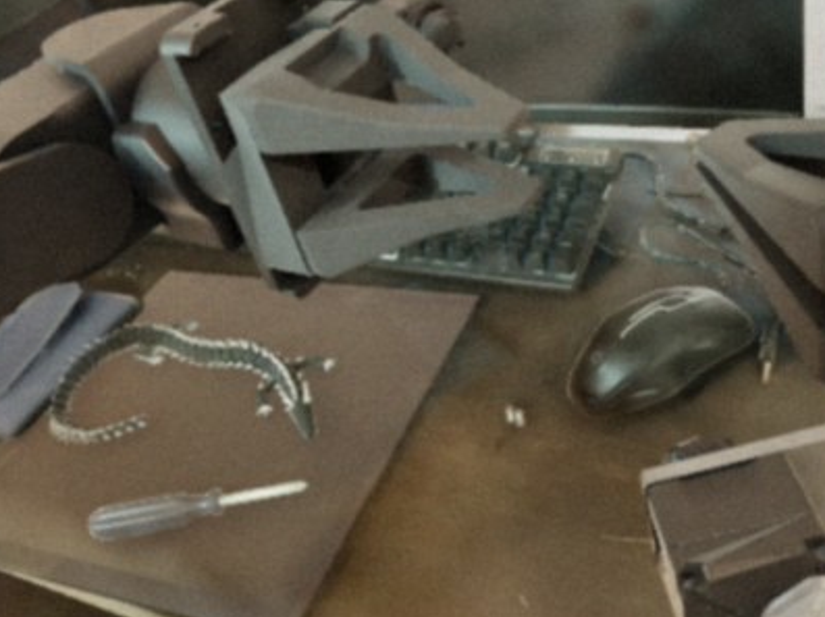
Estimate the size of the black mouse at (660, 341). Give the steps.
True span ≈ 12.1 cm
Opposite edges: (571, 400), (727, 297)
Apparent span = √((727 − 571)² + (400 − 297)²) = 187 px
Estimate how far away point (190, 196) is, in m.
0.319
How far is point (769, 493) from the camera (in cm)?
14.9
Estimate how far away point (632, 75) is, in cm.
59.8
